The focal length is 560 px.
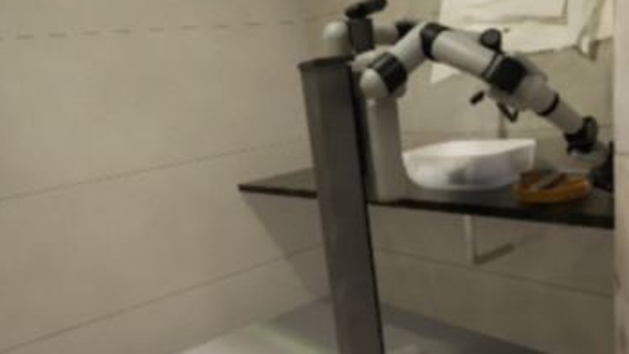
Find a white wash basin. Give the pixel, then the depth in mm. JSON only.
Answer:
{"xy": [458, 163], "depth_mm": 1901}

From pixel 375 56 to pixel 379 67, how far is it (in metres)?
0.096

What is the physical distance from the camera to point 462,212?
176.5cm

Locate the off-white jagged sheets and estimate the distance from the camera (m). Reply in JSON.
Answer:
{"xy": [532, 0], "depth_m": 1.993}

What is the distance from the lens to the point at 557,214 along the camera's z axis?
151.4 cm

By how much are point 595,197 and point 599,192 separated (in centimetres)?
7.0

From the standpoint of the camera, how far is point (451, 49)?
1370 mm

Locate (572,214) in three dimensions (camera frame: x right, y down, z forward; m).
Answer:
(0.682, 0.099, 1.482)

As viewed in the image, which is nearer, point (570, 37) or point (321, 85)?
point (321, 85)

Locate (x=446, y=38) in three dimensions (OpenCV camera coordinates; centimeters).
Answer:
(31.8, -33.1, 138.9)

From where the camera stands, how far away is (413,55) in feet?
4.746

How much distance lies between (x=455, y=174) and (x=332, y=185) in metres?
0.574

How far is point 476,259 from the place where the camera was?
212.1 centimetres

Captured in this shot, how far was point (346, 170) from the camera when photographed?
1556 millimetres

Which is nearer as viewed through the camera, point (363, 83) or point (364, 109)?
point (363, 83)

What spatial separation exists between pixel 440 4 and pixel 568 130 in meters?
1.122

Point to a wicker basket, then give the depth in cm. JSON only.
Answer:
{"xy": [579, 190], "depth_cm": 161.5}

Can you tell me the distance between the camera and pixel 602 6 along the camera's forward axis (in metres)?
1.829

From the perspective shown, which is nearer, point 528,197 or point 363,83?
point 363,83

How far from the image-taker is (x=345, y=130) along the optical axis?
154.3 centimetres
